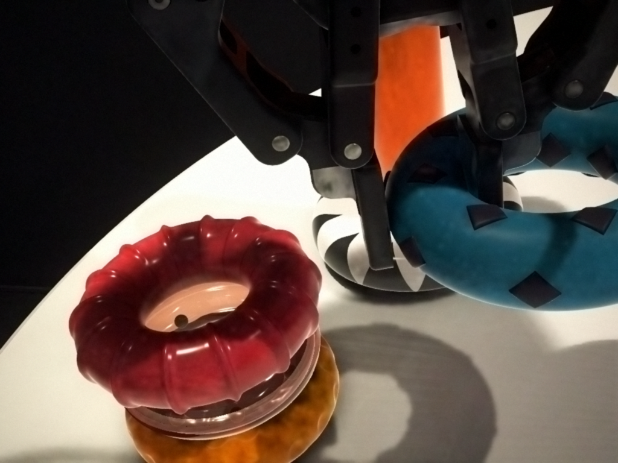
Operator: I need to know: is the red ring at (113, 288) over 21 cm from the camera? True or false?
Robot: True
Operator: Checking: how far is point (152, 274) from my camera right now? Measure in cm. Use a full sentence.
Robot: Point (152, 274) sits 31.0 cm from the camera.
Operator: how far away is point (315, 32) from the camera in this shot
Measure in cm. Use a full sentence.
Robot: Seen from the camera, point (315, 32) lies at a depth of 156.7 cm.
